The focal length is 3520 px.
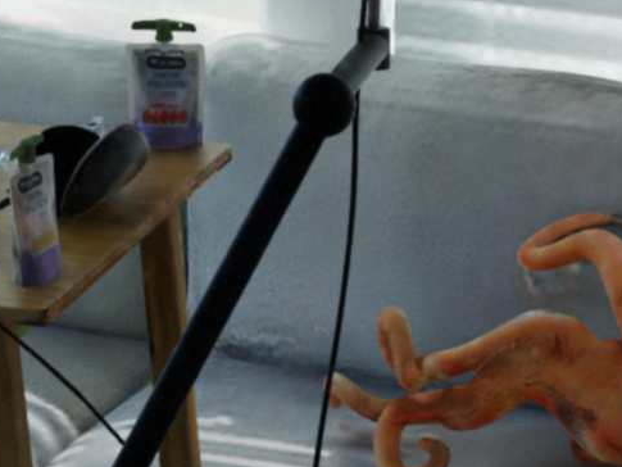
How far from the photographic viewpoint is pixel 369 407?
13.571 ft

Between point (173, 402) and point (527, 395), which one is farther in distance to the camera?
point (527, 395)

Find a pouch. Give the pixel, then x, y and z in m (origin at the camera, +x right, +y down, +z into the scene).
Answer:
[177, 89], at (-0.133, -0.144, 3.522)

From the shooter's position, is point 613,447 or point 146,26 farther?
point 613,447

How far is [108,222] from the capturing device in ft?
10.930

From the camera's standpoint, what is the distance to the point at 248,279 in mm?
2605

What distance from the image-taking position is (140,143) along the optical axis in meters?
3.366

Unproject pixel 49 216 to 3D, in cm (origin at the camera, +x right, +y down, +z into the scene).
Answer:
(-23.6, -1.6, 318.5)

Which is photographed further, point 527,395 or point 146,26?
point 527,395

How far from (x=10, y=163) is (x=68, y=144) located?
0.318ft

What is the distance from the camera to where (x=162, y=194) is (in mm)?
3410

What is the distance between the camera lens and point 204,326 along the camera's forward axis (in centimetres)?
259.9

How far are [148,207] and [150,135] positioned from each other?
17.6 cm

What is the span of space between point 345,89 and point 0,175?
934mm

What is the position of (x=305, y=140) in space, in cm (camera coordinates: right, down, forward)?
(-0.4, -6.9, 259.6)

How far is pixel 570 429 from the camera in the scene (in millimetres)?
3963

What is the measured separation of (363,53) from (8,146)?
2.881ft

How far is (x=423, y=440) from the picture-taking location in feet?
13.189
